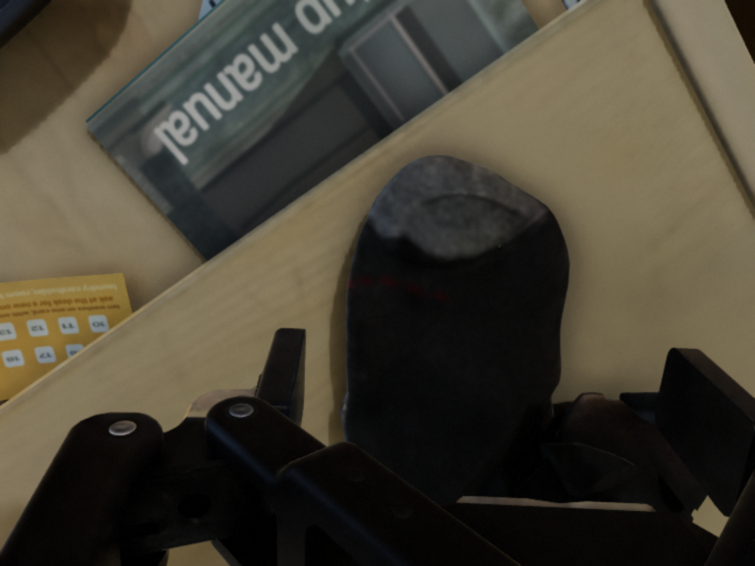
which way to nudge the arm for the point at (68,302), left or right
left
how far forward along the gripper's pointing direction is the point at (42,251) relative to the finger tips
96 millimeters
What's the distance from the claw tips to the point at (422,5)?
132 millimeters
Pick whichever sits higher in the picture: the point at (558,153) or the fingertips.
the point at (558,153)
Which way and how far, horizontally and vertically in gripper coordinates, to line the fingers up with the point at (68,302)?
left 152 millimeters, down 22 millimeters
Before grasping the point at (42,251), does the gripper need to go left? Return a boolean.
true
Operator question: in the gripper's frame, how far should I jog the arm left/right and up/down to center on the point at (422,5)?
left 9 millimeters, up 91 millimeters
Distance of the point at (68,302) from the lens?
263 millimeters
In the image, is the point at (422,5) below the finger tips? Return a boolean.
false
